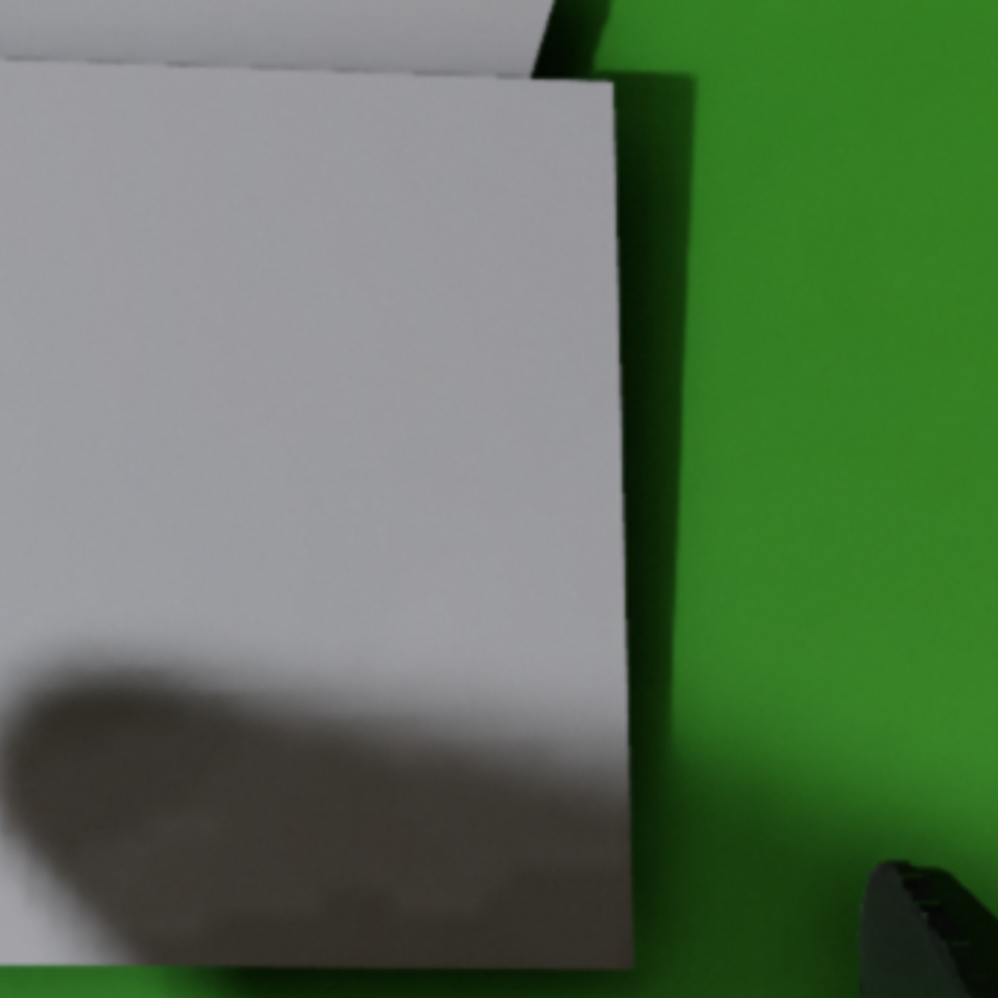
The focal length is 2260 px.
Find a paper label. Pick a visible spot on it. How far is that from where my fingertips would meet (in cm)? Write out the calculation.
Where the fingertips would meet: pixel (155, 886), depth ≈ 9.7 cm
Paper label: pixel (113, 588), depth ≈ 12.2 cm
Forward = object depth − fingertip depth = 12.2 − 9.7 = 2.5 cm
Right of the fingertips ≈ -0.3 cm
Down from the fingertips ≈ -1.2 cm
Distance = √(forward² + right² + down²) = √(2.5² + (-0.3)² + (-1.2)²) = 2.8 cm
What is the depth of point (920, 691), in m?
0.12
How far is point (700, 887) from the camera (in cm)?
12.4
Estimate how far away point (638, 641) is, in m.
0.12
